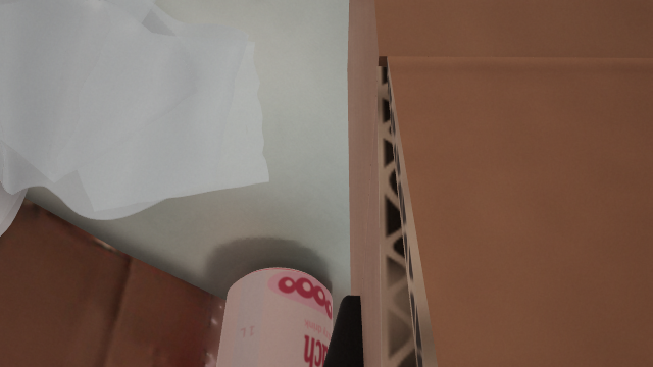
Input: In this picture, how far from the camera is the spot at x=348, y=323?
Output: 107 mm
Input: I want to know how far the spot at x=508, y=285 is from the camera.
Output: 46 mm
Input: what is distance of the spot at x=49, y=229 to the camera
Output: 408 mm
Input: Tell me how far into the scene the spot at x=628, y=283 sits, measured from the camera.
Output: 46 mm
Input: So how far away from us is the spot at x=500, y=65 in this picture?
Output: 72 mm
Input: Estimate the real-world distance between the spot at x=49, y=229 and the spot at x=628, y=283.
Output: 418 mm
